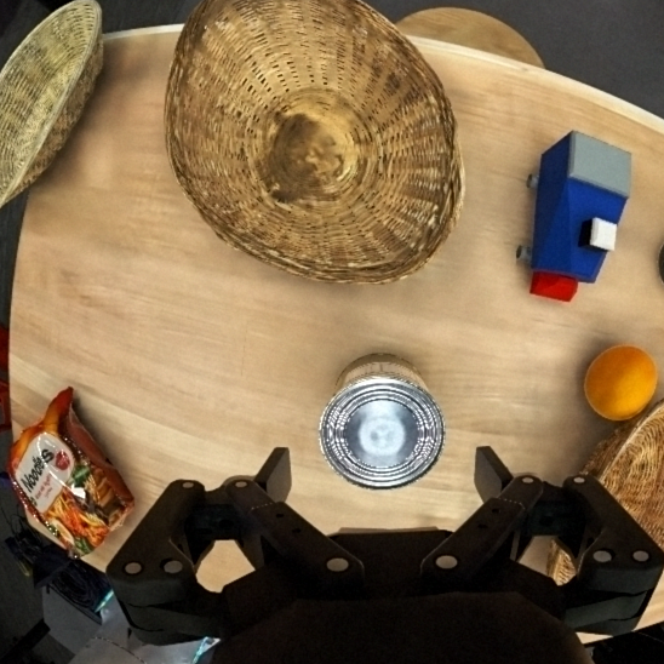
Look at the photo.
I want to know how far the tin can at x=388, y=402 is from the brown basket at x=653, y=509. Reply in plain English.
Looks like 12.0in.

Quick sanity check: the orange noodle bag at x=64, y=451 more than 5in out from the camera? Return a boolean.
True

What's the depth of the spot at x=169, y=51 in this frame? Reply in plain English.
Its depth is about 10.1in.

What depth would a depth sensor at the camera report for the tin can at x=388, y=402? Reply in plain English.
That's 7.6in.

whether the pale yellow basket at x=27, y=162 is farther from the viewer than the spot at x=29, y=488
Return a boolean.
False

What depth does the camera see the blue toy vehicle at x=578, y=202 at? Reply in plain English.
Its depth is about 7.1in.

